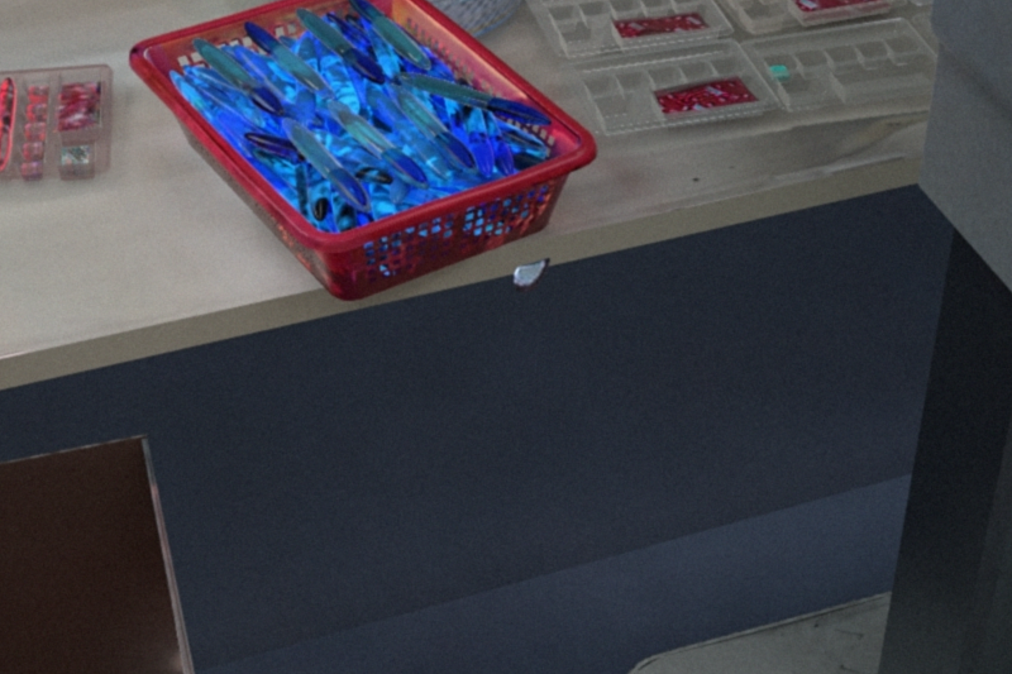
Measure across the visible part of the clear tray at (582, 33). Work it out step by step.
Physical size ≈ 15.1 cm
Opposite edges: (540, 27), (715, 4)
Size in the image = √((715 - 540)² + (27 - 4)²) = 177 px
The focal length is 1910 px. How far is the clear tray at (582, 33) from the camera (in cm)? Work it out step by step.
Depth = focal length × physical size / size in the image = 1910 × 15.1 / 177 = 162.9 cm
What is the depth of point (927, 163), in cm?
127.2
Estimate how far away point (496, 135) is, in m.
1.34
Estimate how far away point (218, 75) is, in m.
1.38
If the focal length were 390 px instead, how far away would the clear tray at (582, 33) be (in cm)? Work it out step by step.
Depth = focal length × physical size / size in the image = 390 × 15.1 / 177 = 33.3 cm
